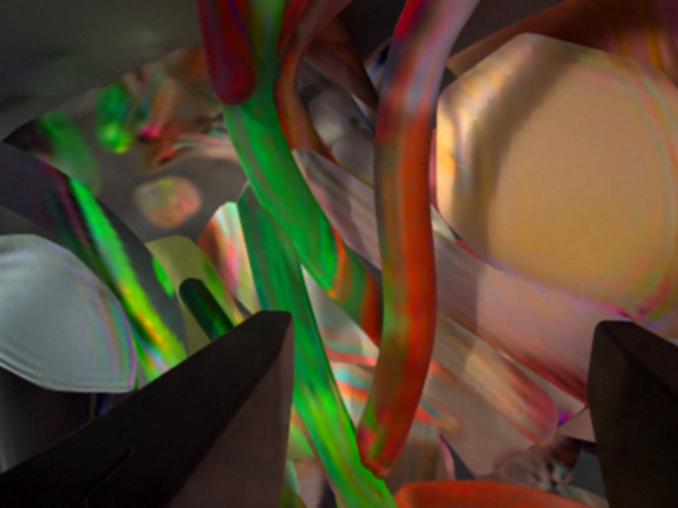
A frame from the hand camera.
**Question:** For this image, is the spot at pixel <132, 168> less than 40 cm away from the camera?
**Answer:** Yes.

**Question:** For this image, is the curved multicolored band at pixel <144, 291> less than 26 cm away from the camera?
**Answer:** Yes.

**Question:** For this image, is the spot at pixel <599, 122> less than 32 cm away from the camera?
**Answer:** Yes.

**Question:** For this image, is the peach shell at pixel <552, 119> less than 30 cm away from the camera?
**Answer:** Yes.

